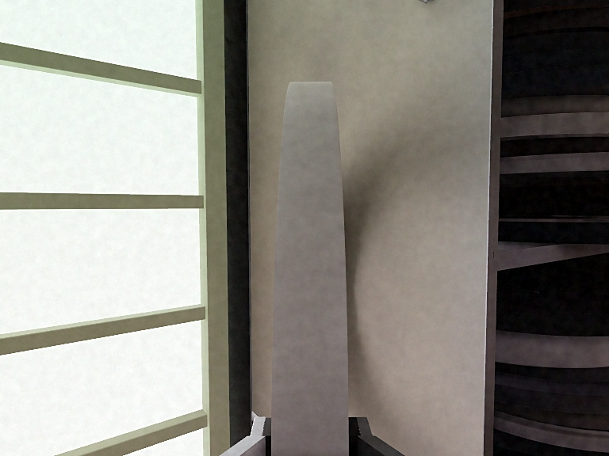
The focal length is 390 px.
distance from fingertips to the dark roll at (x=523, y=397):
0.382 metres
distance from fingertips to the black roll at (x=582, y=77):
0.450 metres
distance from fingertips to the black disc at (x=581, y=229):
0.380 metres
distance from fingertips to the thin trim roll at (x=525, y=125):
0.427 metres
distance from fingertips to the round disc at (x=599, y=169):
0.436 metres
